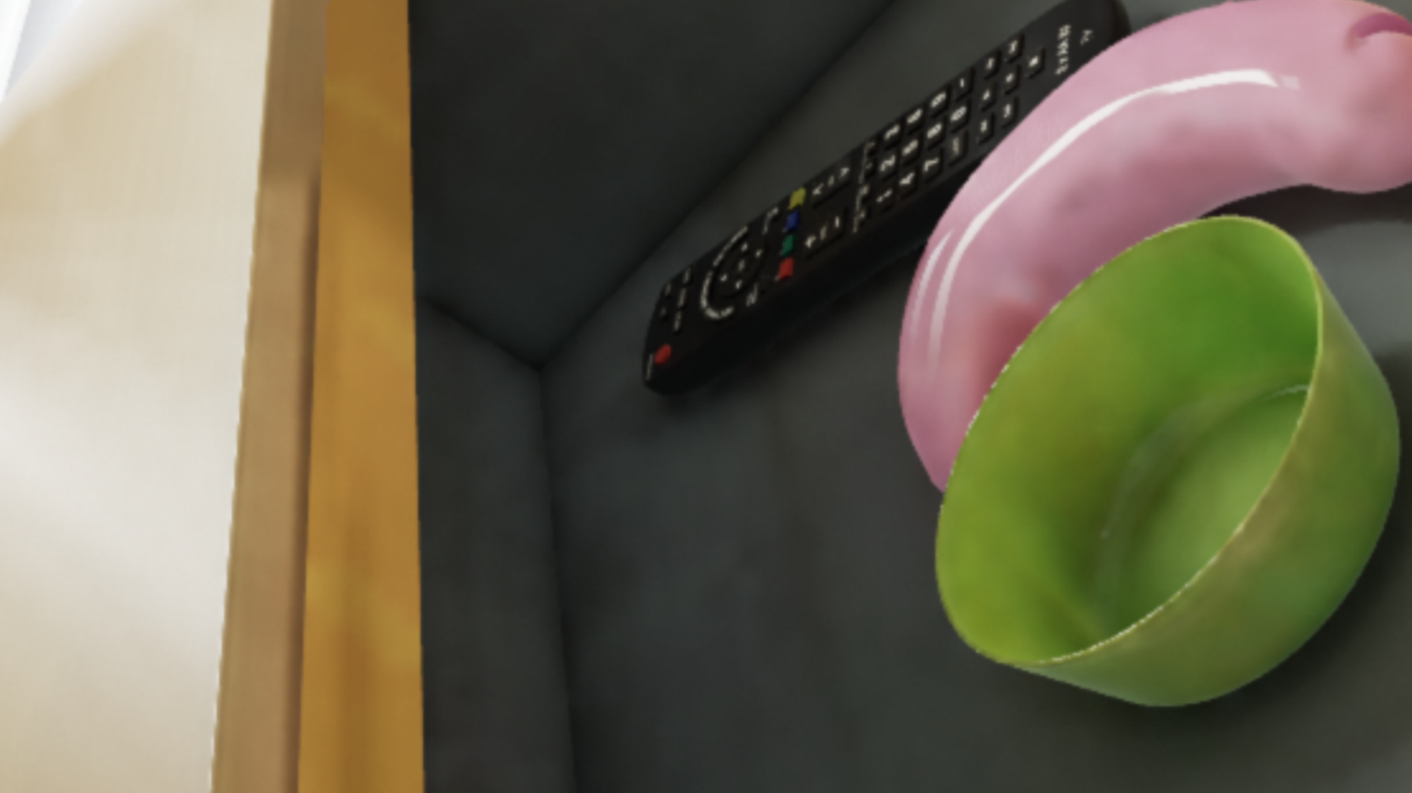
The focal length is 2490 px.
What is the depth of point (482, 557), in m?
0.831
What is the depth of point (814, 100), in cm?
90.3
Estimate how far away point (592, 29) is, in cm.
87.6
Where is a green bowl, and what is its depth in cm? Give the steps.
Location: (1224, 350)
Opposite edges: (995, 660), (1343, 312)
Span in the image = √((1343 − 995)² + (660 − 312)²) = 492 px
Real span ≈ 11.8 cm
Depth = focal length × real span / span in the image = 2490 × 11.8 / 492 = 59.7 cm
